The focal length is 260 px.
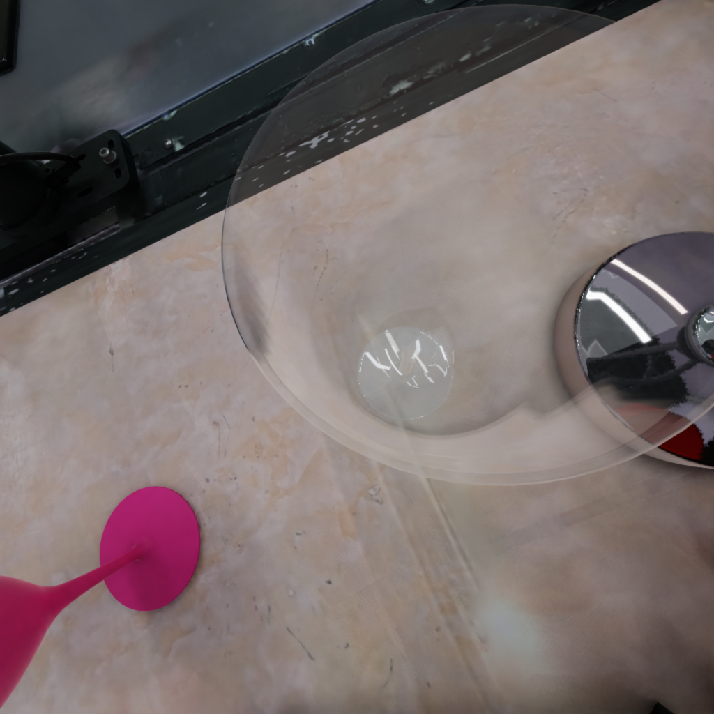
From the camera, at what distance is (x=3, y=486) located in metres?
0.211

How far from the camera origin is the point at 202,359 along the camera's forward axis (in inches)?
8.23

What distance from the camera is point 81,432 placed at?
0.211 metres

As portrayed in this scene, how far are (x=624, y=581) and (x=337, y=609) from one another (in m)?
0.169

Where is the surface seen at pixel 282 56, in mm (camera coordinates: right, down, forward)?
(-76, -303, 261)

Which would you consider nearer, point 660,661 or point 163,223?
point 660,661

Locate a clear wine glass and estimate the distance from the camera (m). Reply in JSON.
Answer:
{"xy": [518, 315], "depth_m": 0.084}

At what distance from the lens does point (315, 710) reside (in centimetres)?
15.6

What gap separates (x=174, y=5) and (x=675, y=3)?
0.511 metres

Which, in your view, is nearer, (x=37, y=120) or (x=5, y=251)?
(x=5, y=251)

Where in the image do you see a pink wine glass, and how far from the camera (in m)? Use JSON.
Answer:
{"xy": [138, 540], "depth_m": 0.181}

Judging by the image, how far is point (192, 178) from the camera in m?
0.254

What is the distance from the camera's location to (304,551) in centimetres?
17.3

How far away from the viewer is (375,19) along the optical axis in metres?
0.251

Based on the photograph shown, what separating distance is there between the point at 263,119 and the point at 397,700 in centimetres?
46.1

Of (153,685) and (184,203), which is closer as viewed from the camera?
(153,685)

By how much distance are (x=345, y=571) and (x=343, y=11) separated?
505mm

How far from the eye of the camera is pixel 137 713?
0.168 m

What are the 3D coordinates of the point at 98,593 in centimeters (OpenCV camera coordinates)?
(-18.5, 16.9, 18.5)
